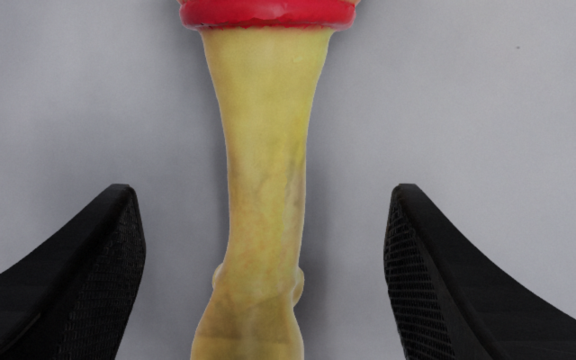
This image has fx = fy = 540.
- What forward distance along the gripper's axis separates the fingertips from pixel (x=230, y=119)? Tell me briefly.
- 4 cm in the pointing direction.
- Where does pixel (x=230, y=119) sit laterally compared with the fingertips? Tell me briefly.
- 1 cm left.
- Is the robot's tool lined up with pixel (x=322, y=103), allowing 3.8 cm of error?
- Yes.
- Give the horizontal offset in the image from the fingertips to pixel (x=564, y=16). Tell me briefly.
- Estimate: 9 cm right.
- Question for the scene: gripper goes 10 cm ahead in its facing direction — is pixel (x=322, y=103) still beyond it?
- No.
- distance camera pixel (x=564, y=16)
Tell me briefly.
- Estimated at 16 cm.
